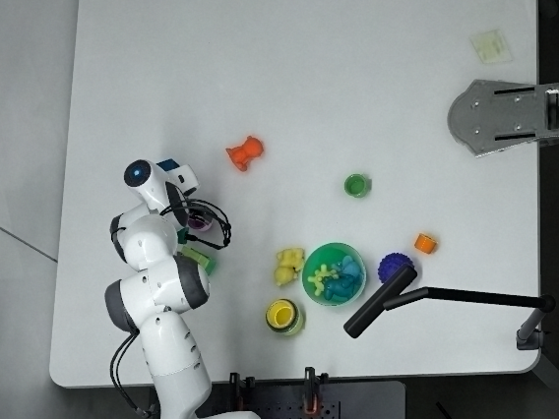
Taking depth into account, the yellow container seen at <279, 308> and the yellow sticky note seen at <491, 43> are eighty centimetres apart.
In camera coordinates, the teal toy seen at <346, 285> has a depth of four hundred twenty-eight centimetres.
The camera is separated from the red orange toy seen at <238, 159> by four hundred fifty-three centimetres.
